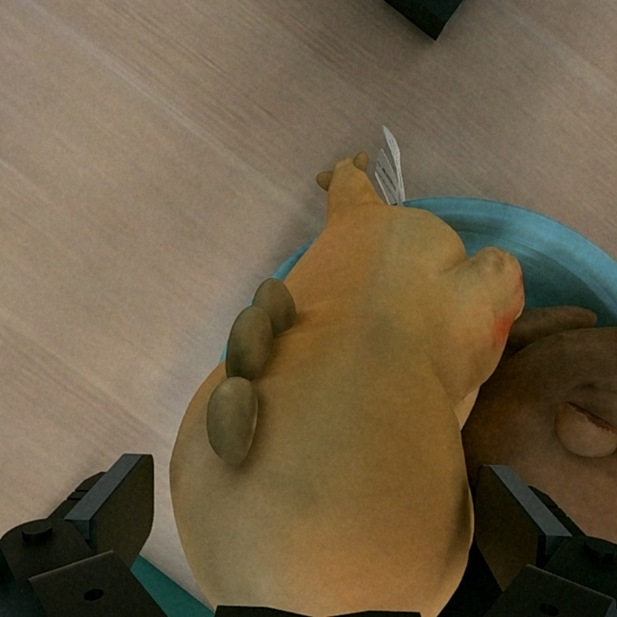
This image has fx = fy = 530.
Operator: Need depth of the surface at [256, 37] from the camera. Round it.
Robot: 13 inches
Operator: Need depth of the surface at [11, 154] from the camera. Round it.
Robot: 14 inches
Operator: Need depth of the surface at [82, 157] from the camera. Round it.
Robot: 14 inches
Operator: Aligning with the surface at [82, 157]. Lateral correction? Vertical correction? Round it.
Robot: left 6 inches, then up 5 inches
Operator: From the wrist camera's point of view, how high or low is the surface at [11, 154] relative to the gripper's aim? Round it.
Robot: up 5 inches
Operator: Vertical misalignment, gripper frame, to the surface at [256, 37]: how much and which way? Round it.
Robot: up 8 inches
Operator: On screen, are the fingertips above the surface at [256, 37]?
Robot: no
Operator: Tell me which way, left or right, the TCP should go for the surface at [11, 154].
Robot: left
